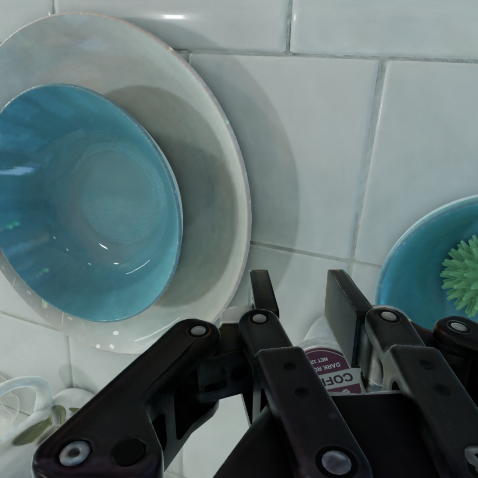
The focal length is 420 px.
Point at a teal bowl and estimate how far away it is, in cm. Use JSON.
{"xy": [60, 182], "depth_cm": 29.6}
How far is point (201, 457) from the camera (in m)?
0.344
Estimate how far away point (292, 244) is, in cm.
26.0
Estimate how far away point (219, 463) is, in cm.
33.9
